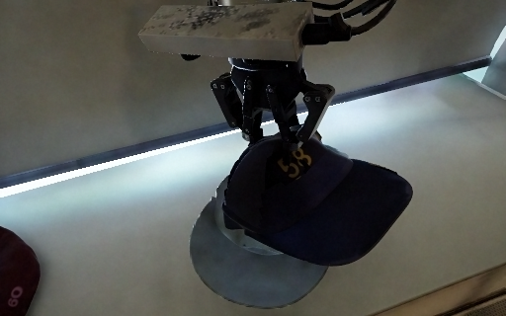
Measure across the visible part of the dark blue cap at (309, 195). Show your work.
Actual size ≈ 17.6 cm
Edge pixels: (234, 163), (388, 230)
Apparent size = √((388 − 234)² + (230 − 163)²) = 168 px
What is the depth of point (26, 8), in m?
0.414
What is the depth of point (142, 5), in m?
0.448
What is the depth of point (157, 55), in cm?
49.4
